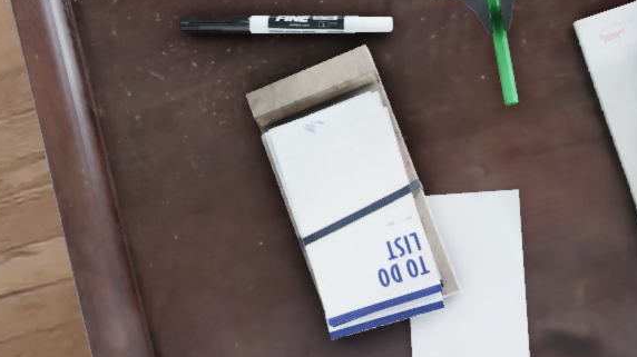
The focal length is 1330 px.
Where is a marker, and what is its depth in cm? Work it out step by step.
Position in the image: (285, 26)
Edge pixels: (249, 24), (393, 24)
Apparent span = 393 - 249 = 144 px
True span: about 9.0 cm
Depth = focal length * true span / apparent span = 1330 * 9.0 / 144 = 83.1 cm
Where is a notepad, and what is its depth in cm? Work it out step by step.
Position in the image: (333, 128)
Edge pixels: (310, 68), (398, 321)
Apparent span = sqrt((398 - 310)^2 + (321 - 68)^2) = 268 px
True span: about 16.5 cm
Depth = focal length * true span / apparent span = 1330 * 16.5 / 268 = 81.9 cm
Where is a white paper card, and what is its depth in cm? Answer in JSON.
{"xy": [488, 237], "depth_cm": 80.4}
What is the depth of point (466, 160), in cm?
81.2
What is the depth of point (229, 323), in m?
0.835
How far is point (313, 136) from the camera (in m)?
0.810
